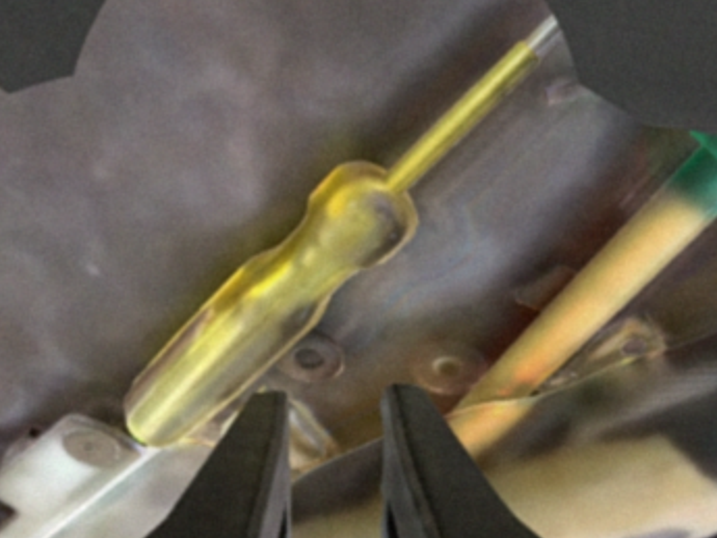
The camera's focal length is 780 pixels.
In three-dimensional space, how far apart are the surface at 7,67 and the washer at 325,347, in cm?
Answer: 13.8 centimeters
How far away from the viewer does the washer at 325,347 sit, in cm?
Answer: 15.3 centimeters
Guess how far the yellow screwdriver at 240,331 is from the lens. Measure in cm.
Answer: 13.3 centimeters
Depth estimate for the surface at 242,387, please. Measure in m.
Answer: 0.142 meters
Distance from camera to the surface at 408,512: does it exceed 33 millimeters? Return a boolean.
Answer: true
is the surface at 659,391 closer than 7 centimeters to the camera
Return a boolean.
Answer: false
